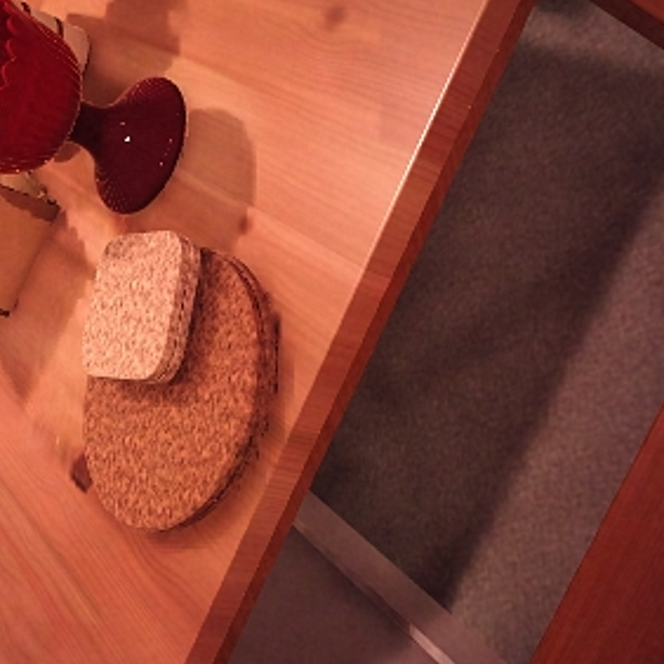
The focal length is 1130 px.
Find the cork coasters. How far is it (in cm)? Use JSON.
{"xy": [166, 271], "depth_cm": 72.9}
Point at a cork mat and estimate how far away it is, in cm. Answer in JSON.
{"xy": [173, 432], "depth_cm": 72.5}
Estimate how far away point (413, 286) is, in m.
1.634
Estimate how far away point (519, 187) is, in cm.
152.5
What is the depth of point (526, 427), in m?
1.424
